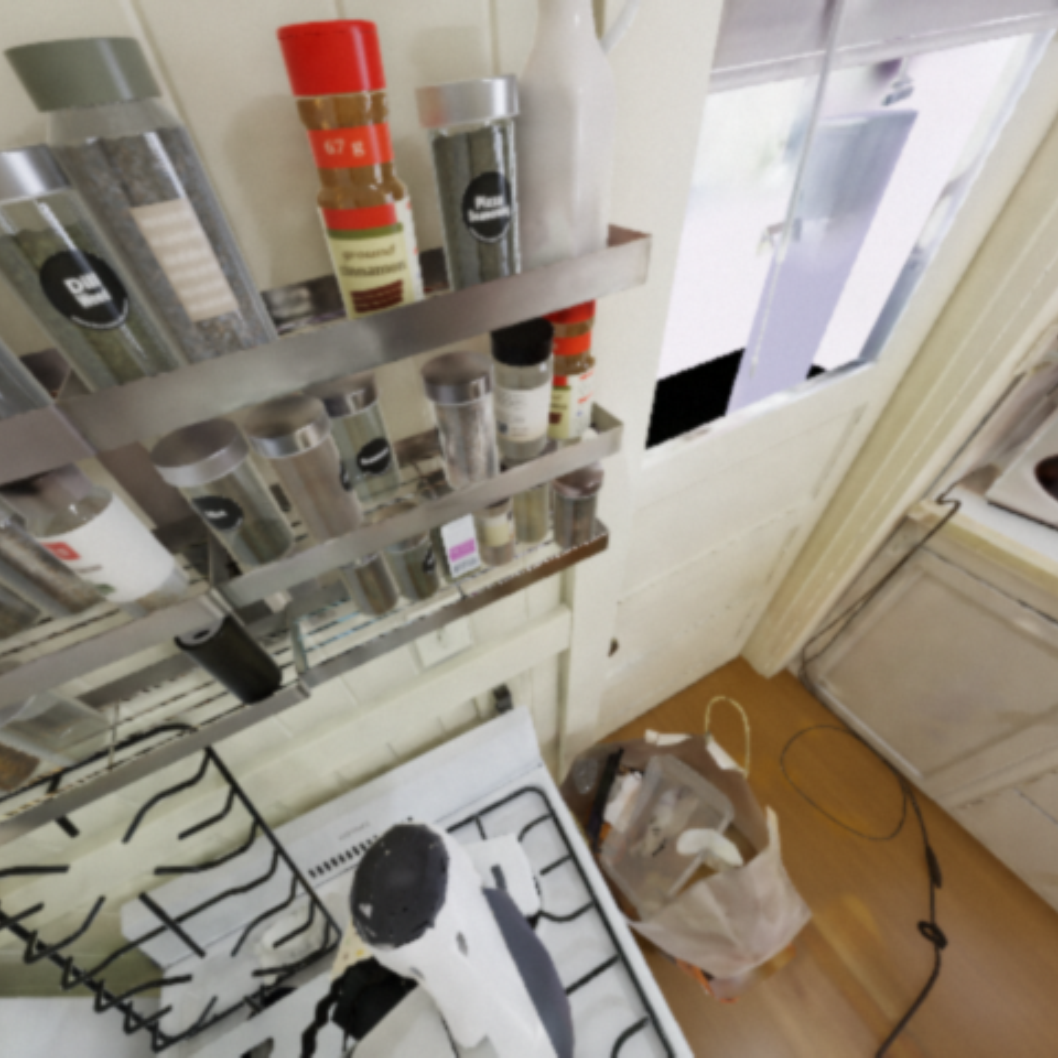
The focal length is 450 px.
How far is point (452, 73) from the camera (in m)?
0.242
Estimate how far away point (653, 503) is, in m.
0.824
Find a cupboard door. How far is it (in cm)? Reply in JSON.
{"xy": [977, 666], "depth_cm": 115.1}
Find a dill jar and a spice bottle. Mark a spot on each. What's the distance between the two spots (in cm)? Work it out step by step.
Dill jar: at (93, 325), depth: about 18.7 cm
Spice bottle: at (175, 195), depth: about 17.3 cm
Difference in the image plane: about 6.2 cm
Depth difference = 18.7 - 17.3 = 1.4 cm
Total distance = sqrt(difference in the image plane^2 + depth difference^2) = sqrt(6.2^2 + 1.4^2) = 6.4 cm
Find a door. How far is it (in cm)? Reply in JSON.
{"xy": [728, 521], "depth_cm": 102.4}
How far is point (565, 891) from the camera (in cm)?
65.7
